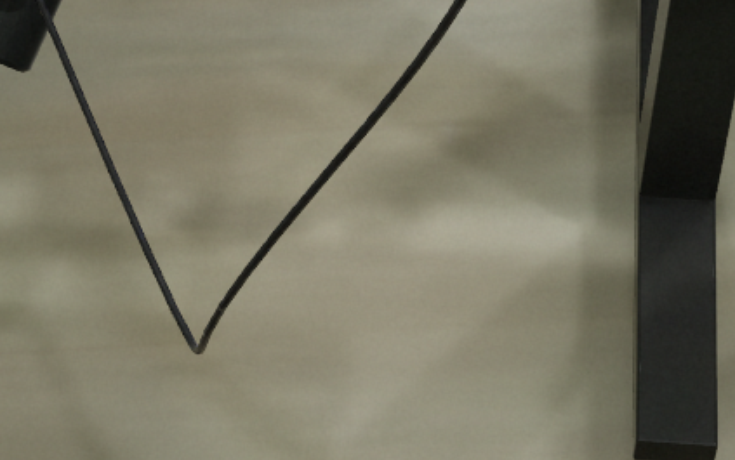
distance camera the spot at 680,221
No need to be exact. about 2.6 metres
How far into the scene is the spot at 247,169, counting from the camera? No need to be exact. about 2.7 metres
At what distance from the camera does the spot at 516,322 appear? No need to be exact. about 2.6 metres
what is distance of the spot at 52,349 to the camera
No need to be exact. about 2.6 metres
How far away from the viewer does the spot at 421,396 sit? No need to be exact. about 2.6 metres
Find the distance between the spot at 473,417 and the camera. No need to be exact. about 2.6 metres
Depth to the spot at 647,99, please. No need to be exact. about 2.6 metres
